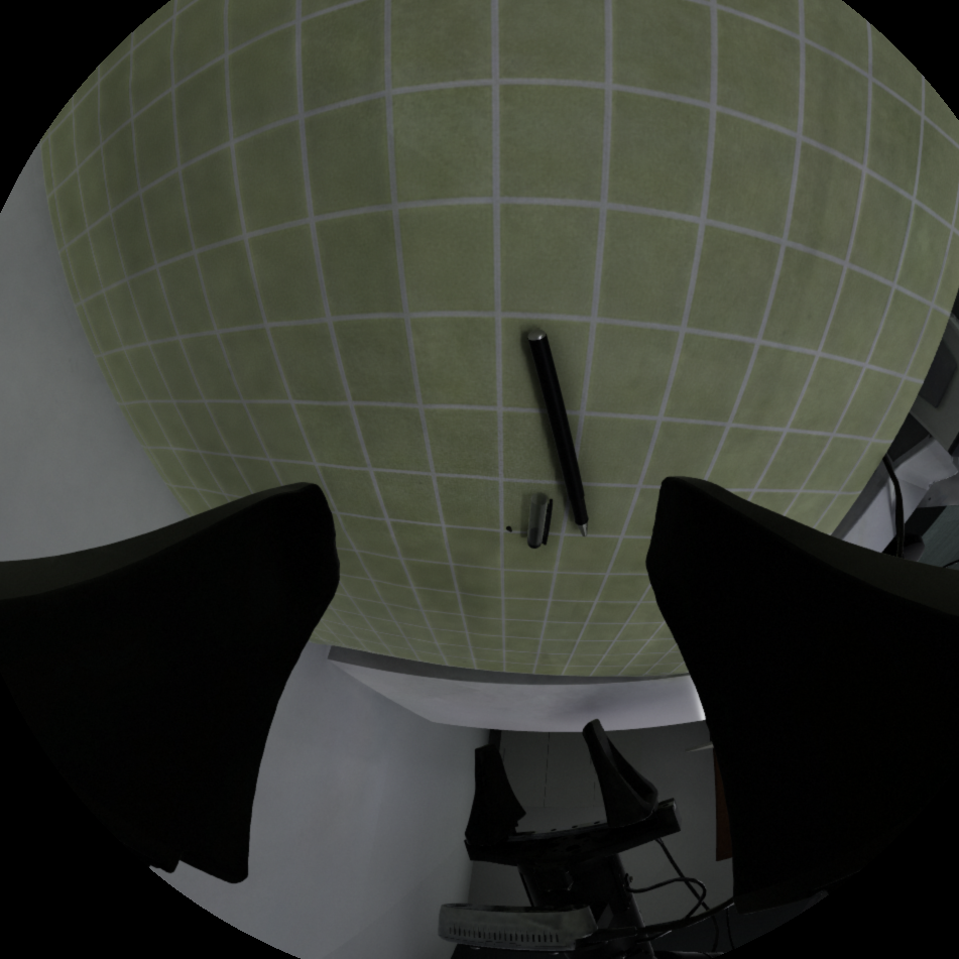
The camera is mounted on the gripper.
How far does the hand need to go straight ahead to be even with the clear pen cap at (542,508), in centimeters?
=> 12.4 centimeters or so.
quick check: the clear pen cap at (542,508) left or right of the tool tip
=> It's right for the clear pen cap at (542,508).
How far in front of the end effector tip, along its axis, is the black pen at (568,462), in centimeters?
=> Looks like 11.1 centimeters.
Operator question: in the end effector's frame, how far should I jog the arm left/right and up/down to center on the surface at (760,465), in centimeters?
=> It's 15.1 centimeters right and 3.2 centimeters down.
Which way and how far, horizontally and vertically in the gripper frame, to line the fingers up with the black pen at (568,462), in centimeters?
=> Move 3.4 centimeters right and 2.9 centimeters down.
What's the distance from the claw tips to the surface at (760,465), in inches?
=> Looks like 7.5 inches.
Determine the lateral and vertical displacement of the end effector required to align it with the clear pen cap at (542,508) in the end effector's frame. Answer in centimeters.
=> Move 2.3 centimeters right and 6.2 centimeters down.
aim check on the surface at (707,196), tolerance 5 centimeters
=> No.
